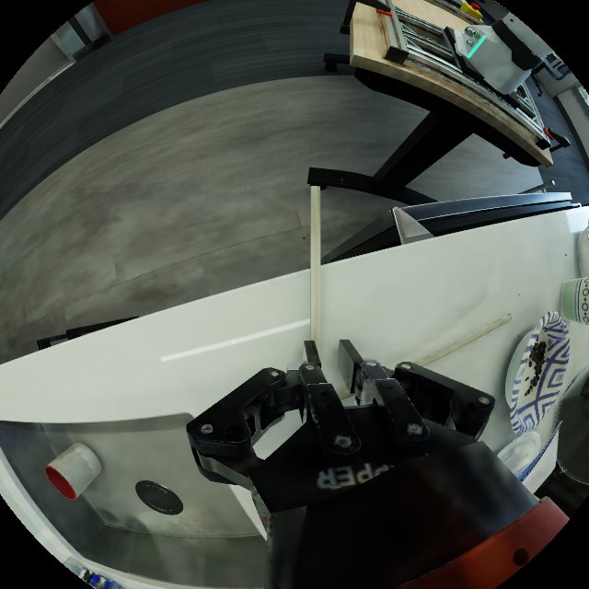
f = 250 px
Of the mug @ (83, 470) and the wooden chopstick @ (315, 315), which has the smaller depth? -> wooden chopstick
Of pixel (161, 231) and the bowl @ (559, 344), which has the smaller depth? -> bowl @ (559, 344)
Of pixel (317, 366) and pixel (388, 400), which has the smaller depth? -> pixel (388, 400)
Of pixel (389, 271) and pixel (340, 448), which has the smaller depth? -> pixel (340, 448)
